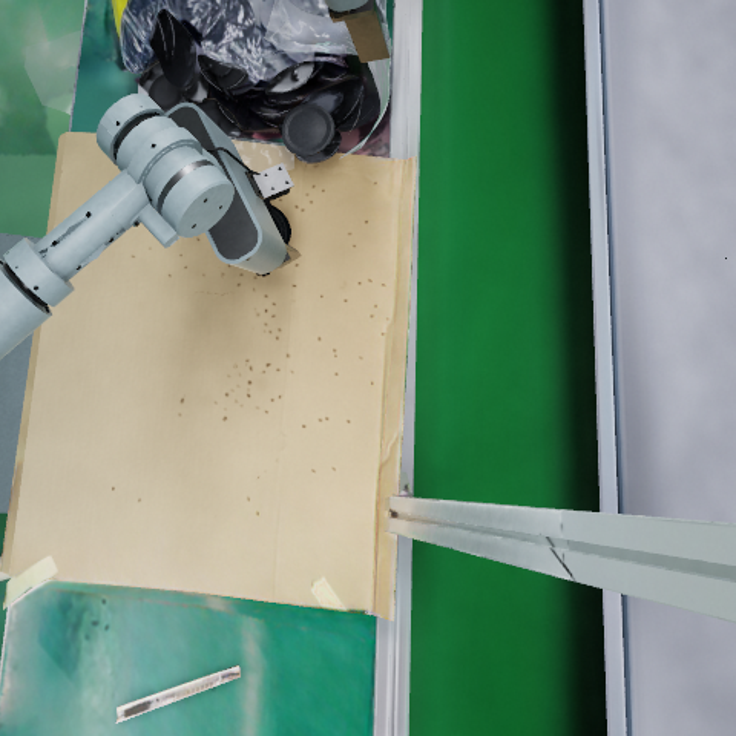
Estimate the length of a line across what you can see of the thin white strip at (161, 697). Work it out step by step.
Actual span ≈ 13.5 cm
Edge pixels: (118, 714), (238, 669)
Apparent span = √((238 - 118)² + (714 - 669)²) = 128 px
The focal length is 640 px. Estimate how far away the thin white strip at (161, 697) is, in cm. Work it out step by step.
Distance from the camera = focal length · actual span / apparent span = 640 · 13.5 / 128 = 67.5 cm
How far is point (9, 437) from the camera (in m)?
1.120
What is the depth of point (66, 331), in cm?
75.1
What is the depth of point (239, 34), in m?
0.778
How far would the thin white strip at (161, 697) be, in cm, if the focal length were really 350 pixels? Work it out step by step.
Distance from the camera = focal length · actual span / apparent span = 350 · 13.5 / 128 = 36.9 cm
